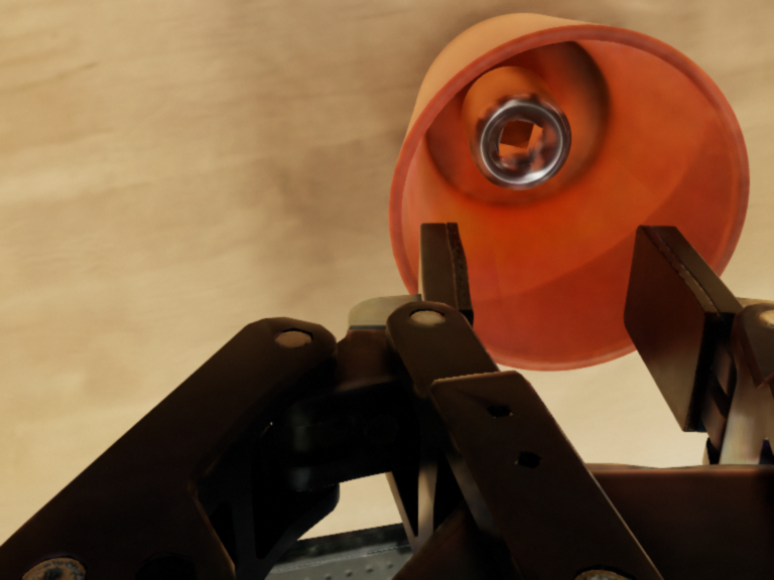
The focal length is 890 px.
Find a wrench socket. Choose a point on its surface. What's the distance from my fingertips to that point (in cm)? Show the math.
Where the fingertips would meet: pixel (541, 271), depth ≈ 17.1 cm
Wrench socket: pixel (523, 168), depth ≈ 24.3 cm
Forward = object depth - fingertip depth = 24.3 - 17.1 = 7.2 cm
Right of the fingertips ≈ 0.8 cm
Down from the fingertips ≈ -2.9 cm
Straight-line distance = sqrt(forward^2 + right^2 + down^2) = sqrt(7.2^2 + 0.8^2 + (-2.9)^2) = 7.8 cm
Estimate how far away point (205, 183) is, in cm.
27.5
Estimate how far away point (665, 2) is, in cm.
25.2
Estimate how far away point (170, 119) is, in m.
0.266
